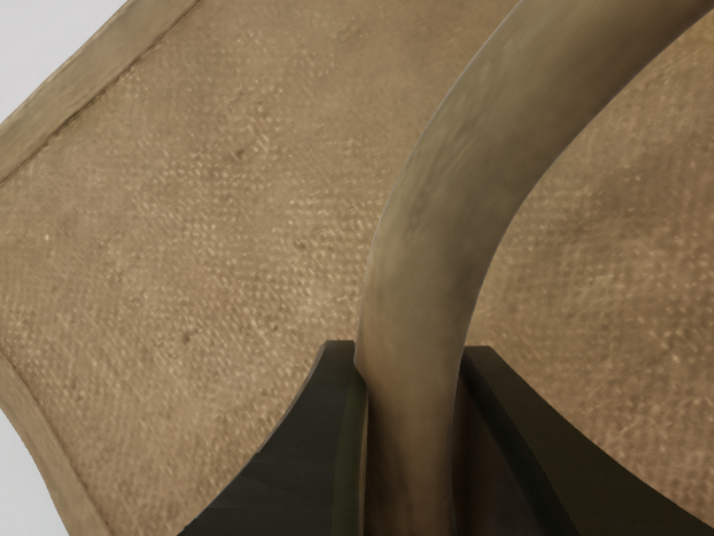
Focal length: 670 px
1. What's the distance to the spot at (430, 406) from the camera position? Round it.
~8cm.
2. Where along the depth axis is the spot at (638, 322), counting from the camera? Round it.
~16cm.
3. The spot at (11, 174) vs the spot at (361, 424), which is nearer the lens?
The spot at (361, 424).
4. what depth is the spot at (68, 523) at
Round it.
~22cm.
